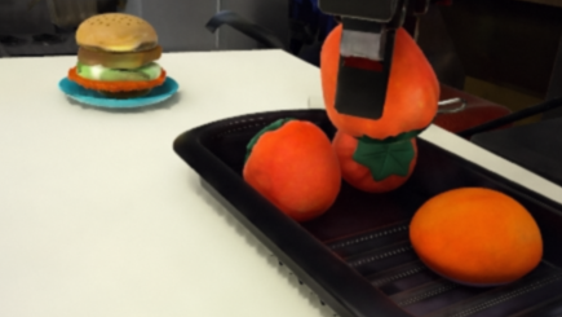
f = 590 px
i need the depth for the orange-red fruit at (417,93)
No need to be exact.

0.25 meters

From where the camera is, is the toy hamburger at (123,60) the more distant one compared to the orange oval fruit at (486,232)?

yes

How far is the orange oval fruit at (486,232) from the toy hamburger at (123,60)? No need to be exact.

0.32 meters

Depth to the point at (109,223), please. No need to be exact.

0.31 meters

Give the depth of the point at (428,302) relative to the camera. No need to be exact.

0.26 meters

